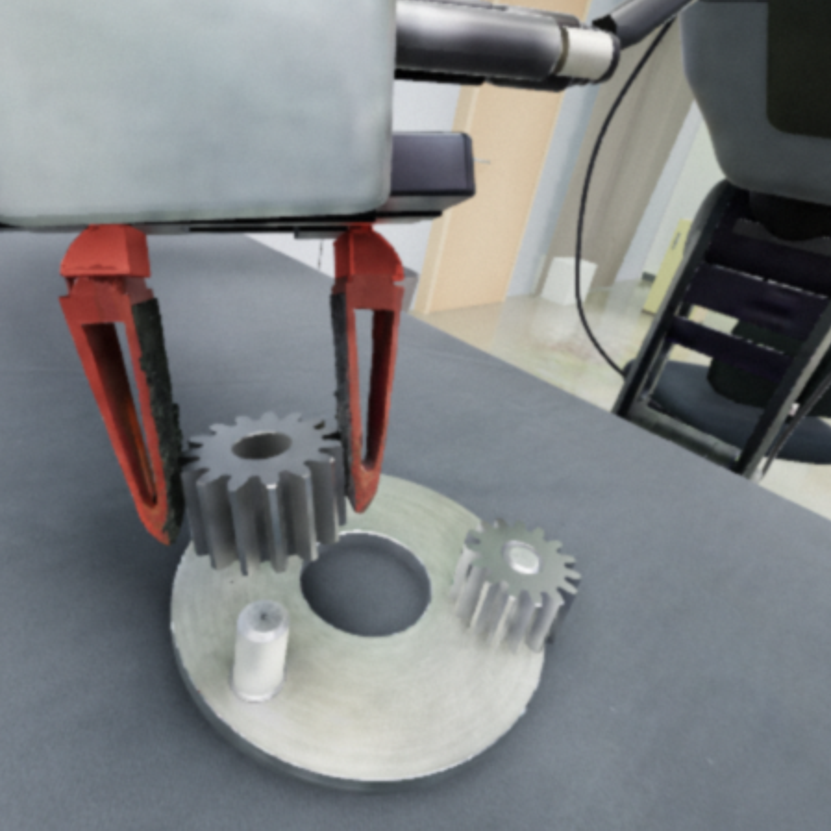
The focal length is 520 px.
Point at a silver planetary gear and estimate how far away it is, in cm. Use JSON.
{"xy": [297, 482], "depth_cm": 12.4}
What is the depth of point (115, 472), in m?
0.237
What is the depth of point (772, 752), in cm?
17.5
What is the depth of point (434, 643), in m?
0.178
